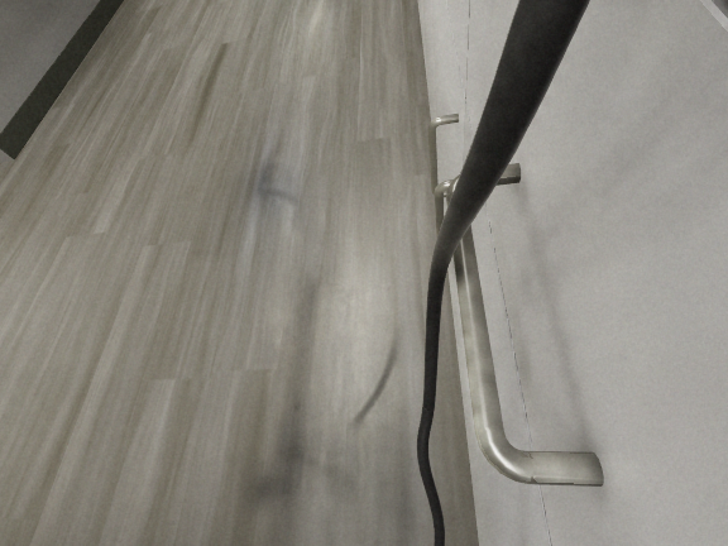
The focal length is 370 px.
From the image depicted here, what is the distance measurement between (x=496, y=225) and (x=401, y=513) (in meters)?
0.703

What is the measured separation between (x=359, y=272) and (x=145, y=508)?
73.2 centimetres

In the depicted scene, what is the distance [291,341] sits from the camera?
934 mm

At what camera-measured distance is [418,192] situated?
3.584 ft

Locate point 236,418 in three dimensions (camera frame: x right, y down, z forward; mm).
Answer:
(-304, 346, 862)

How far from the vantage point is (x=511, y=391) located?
20.0 cm

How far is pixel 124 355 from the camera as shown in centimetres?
101.4

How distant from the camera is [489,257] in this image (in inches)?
9.14

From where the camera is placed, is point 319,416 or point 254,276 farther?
point 254,276

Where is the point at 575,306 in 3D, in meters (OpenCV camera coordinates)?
(0.056, 0.009, 0.099)

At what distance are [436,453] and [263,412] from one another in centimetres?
40.1

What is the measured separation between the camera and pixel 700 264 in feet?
0.172

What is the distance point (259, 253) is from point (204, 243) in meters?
0.214

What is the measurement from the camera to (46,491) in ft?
2.840

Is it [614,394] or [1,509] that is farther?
[1,509]

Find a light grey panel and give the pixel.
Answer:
(464, 8)

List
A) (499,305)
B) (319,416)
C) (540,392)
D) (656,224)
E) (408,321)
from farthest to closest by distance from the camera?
1. (408,321)
2. (319,416)
3. (499,305)
4. (540,392)
5. (656,224)

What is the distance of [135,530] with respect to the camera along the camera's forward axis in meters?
0.784
